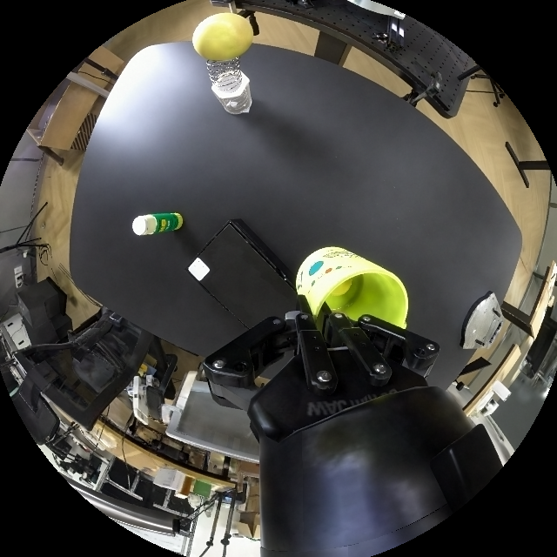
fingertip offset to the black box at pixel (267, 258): 4 cm to the left; 2 cm up; 11 cm forward
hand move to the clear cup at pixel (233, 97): 9 cm to the left; 26 cm up; 13 cm forward
